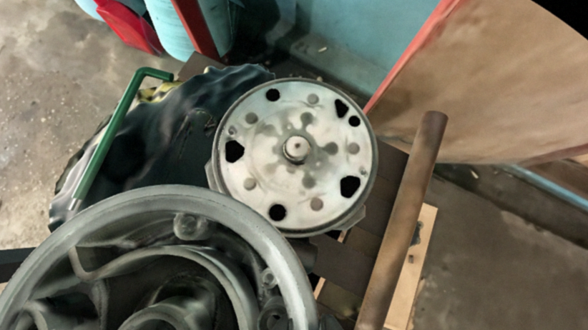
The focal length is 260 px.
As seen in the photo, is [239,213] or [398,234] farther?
[398,234]

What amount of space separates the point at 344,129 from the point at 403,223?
0.420 ft

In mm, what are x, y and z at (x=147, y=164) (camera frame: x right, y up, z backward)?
(-129, 1, -241)

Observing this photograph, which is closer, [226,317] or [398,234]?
[226,317]

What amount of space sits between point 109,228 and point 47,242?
1.9 cm

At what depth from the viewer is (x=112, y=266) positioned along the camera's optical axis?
3.65 inches

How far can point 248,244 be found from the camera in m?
0.111

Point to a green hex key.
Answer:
[104, 139]

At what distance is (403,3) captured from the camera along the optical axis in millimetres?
623

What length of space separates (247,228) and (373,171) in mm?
103

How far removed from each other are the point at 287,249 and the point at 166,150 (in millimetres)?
186

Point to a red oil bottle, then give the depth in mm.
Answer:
[136, 36], 854 mm

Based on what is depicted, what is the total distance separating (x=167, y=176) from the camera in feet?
0.761

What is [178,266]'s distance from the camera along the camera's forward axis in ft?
0.370

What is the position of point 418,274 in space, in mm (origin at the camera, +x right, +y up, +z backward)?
(381, -331, -786)

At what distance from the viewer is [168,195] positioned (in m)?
0.099

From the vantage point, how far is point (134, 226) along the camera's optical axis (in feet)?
0.353

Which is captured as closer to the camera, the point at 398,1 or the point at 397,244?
the point at 397,244

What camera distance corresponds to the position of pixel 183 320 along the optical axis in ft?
0.290
